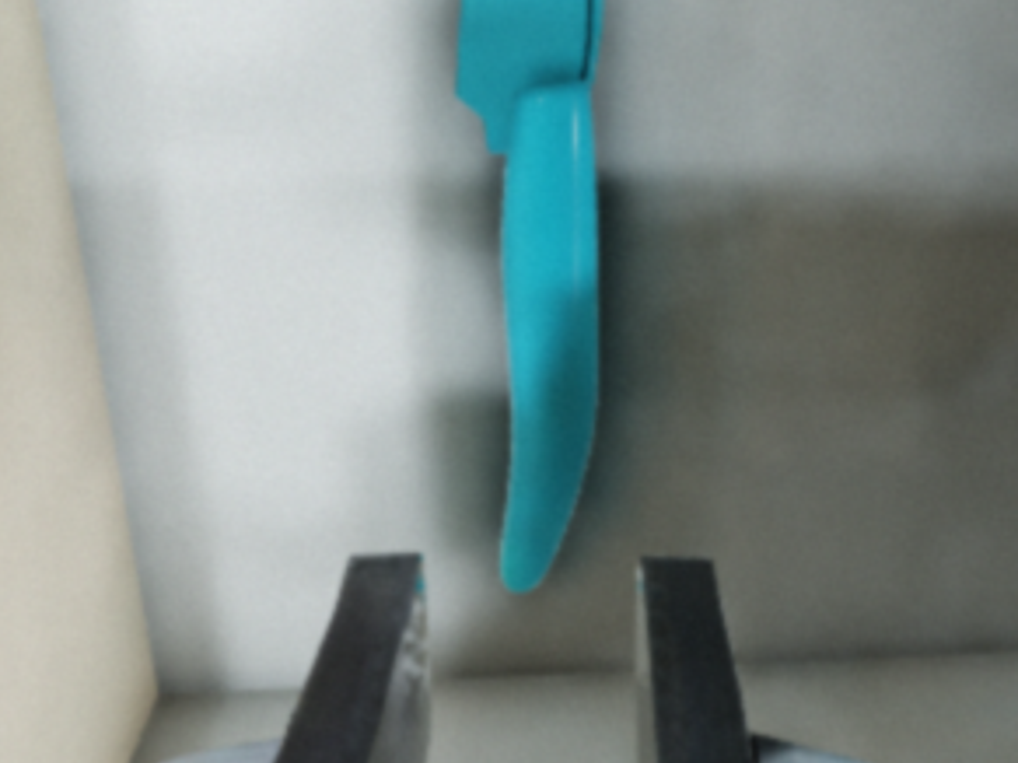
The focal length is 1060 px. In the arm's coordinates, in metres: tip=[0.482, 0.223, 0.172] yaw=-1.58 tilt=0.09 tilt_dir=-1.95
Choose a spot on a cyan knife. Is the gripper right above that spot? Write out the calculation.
Cyan knife: at (540, 383)
Where the gripper would land: (507, 314)
Error right in the image ≈ 0.006 m
Error up in the image ≈ -0.013 m
Image right, in the arm's axes = (cos(yaw), sin(yaw)) = (cos(-1.58), sin(-1.58)) = (-0.009, -1.000)
Image up, in the arm's axes = (-sin(yaw), cos(yaw)) = (1.000, -0.009)
Move = error right × image right + error up × image up = 0.006 × (-0.009, -1.000) + (-0.013) × (1.000, -0.009) = (-0.013, -0.006) m
Target = tip + move = (0.482, 0.223) + (-0.013, -0.006) = (0.469, 0.217) m
Length of the move = √((-0.013)² + (-0.006)²) = 0.014 m
Lined up (within 0.02 m)? 0.014 < 0.02, so yes
